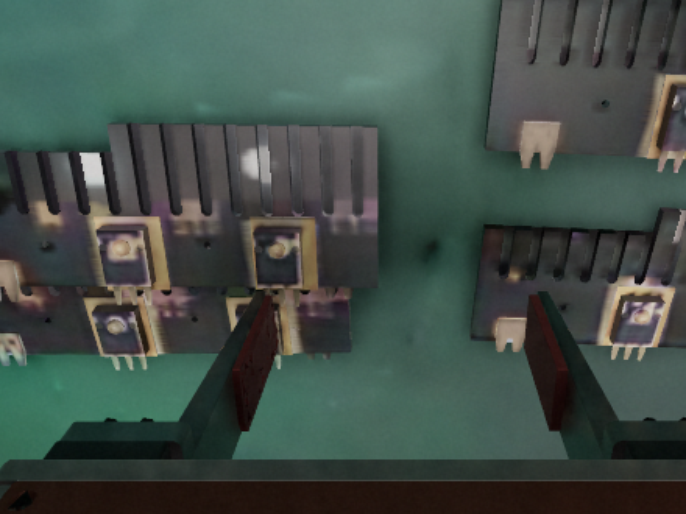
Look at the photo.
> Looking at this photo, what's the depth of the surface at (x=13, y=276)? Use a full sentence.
The distance from the camera to the surface at (x=13, y=276) is 23 cm.
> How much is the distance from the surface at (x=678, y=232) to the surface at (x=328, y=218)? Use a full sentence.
Between the surface at (x=678, y=232) and the surface at (x=328, y=218), the distance is 13 cm.
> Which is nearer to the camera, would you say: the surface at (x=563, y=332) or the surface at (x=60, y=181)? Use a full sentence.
Measured from the camera, the closer of the surface at (x=563, y=332) and the surface at (x=60, y=181) is the surface at (x=563, y=332).
